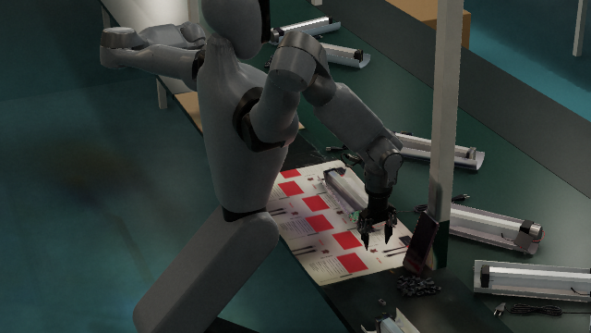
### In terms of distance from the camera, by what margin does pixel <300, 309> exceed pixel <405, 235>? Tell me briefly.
In this image, pixel <300, 309> is behind pixel <405, 235> by roughly 0.97 m.

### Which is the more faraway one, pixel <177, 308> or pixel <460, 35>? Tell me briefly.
Of the two, pixel <177, 308> and pixel <460, 35>, the farther is pixel <177, 308>.

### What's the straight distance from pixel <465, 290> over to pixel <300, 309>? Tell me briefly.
The Euclidean distance from pixel <465, 290> to pixel <300, 309> measures 1.31 m.

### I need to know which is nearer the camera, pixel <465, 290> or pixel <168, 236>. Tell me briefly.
Of pixel <465, 290> and pixel <168, 236>, nearest the camera position is pixel <465, 290>.

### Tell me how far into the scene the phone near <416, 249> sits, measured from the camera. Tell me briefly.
The camera is separated from the phone near <416, 249> by 2.52 m.

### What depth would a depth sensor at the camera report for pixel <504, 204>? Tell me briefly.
The range from the camera to pixel <504, 204> is 2.85 m.

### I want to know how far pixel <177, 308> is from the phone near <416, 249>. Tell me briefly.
From pixel <177, 308> to the phone near <416, 249> it is 0.67 m.

